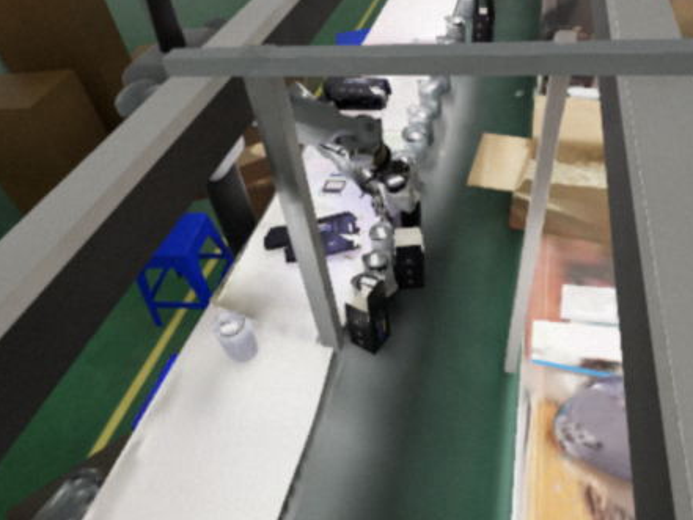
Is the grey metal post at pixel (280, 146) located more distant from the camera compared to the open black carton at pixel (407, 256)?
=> No
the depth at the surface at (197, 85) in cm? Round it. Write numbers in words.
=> Eighty-two centimetres
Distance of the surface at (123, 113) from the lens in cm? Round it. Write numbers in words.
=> One hundred twenty-eight centimetres
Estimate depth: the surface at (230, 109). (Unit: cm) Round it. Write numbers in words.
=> Ninety centimetres
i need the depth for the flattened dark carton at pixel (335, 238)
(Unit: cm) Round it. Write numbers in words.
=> One hundred fifty-eight centimetres
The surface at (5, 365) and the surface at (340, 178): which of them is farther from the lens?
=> The surface at (340, 178)
